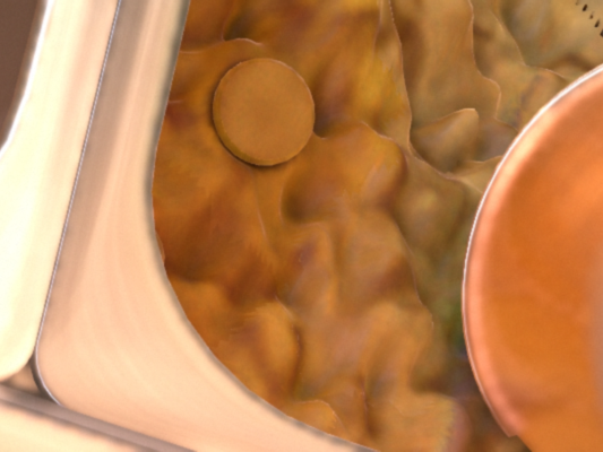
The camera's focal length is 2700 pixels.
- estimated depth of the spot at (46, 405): 52 cm.
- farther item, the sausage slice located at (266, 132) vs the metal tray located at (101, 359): The sausage slice.
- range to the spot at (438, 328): 71 cm.
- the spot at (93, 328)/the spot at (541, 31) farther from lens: The spot at (541, 31).
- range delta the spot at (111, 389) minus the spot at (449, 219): -19 cm.
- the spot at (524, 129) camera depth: 68 cm.
